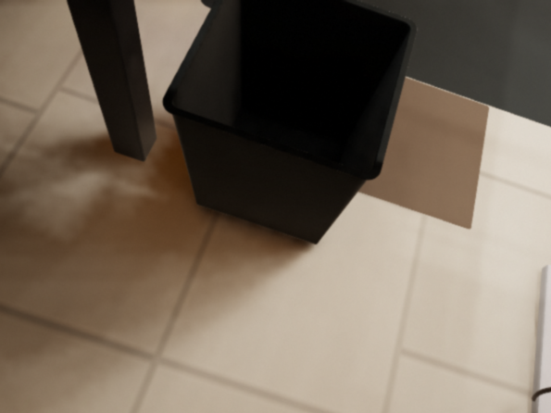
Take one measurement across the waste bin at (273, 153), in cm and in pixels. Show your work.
True size ≈ 24.0 cm
Opposite edges: (177, 69), (388, 139)
Size in pixels = √((388 - 177)² + (139 - 69)²) = 222 px
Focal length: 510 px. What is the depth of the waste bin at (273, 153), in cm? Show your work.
Depth = focal length × true size / size in pixels = 510 × 24.0 / 222 = 55.1 cm
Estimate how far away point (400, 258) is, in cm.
78.8
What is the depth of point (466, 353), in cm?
74.1
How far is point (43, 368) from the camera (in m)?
0.638
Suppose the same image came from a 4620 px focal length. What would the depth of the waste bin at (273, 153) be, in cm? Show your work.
Depth = focal length × true size / size in pixels = 4620 × 24.0 / 222 = 499.5 cm
